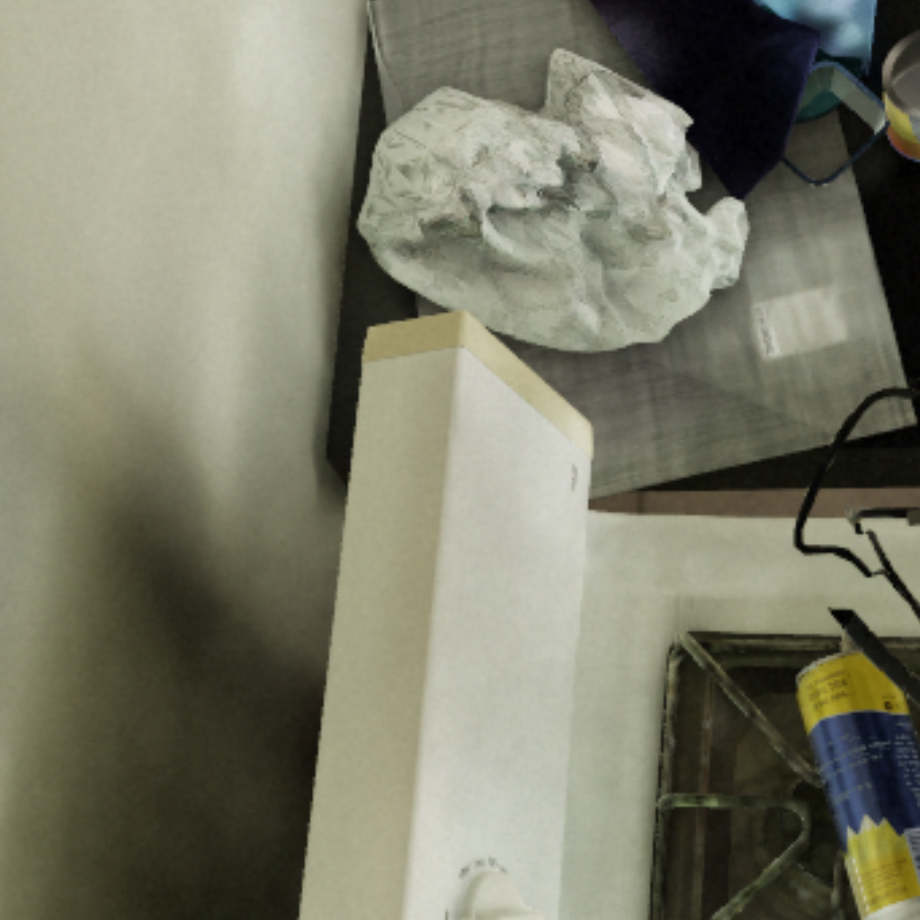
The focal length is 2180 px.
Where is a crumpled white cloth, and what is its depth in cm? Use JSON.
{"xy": [562, 182], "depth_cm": 153.5}
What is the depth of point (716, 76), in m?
1.614
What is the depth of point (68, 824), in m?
1.127
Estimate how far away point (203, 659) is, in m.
1.333
